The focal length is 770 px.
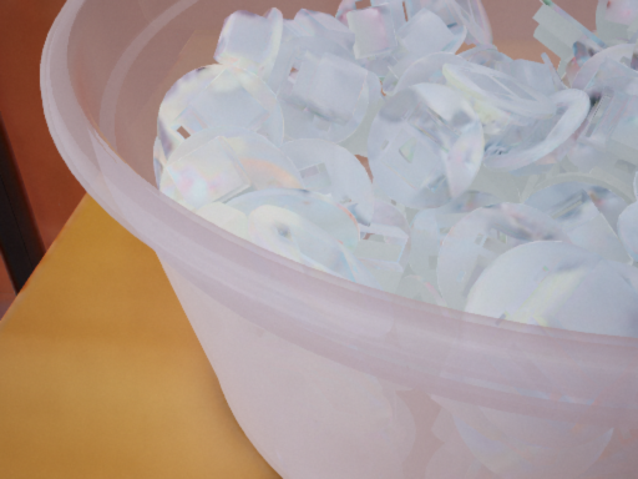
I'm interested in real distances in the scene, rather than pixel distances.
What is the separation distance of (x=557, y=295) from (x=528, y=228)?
7.2cm

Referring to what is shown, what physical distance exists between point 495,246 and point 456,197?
0.058 feet

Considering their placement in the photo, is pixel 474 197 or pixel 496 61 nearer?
pixel 474 197

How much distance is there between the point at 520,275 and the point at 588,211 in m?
0.076

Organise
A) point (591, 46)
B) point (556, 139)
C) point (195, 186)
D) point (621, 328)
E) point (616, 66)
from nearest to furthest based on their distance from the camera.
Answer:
point (621, 328) → point (195, 186) → point (556, 139) → point (616, 66) → point (591, 46)

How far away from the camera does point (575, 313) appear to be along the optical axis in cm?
11.5

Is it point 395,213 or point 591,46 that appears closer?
point 395,213

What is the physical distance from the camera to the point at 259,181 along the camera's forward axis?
19.2 centimetres

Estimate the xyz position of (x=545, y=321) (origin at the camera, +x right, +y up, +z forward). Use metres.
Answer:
(0.034, -0.012, 0.116)

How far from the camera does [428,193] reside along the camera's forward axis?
0.677 ft

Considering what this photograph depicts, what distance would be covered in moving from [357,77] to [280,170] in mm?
46

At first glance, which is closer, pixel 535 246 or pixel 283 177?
pixel 535 246

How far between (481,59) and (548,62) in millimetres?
23

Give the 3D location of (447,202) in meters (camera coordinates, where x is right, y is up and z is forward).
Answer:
(0.034, 0.010, 0.204)

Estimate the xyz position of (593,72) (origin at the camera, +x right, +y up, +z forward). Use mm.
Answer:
(86, 52, 241)

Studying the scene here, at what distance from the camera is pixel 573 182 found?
7.83 inches

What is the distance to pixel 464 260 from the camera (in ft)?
0.615

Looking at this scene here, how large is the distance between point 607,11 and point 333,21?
93 mm

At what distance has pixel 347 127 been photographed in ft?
0.752

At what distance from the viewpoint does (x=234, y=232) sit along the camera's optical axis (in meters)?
0.138

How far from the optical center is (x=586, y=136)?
0.222m

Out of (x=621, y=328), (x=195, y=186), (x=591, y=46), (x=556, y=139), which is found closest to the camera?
(x=621, y=328)

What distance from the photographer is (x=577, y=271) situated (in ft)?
0.388
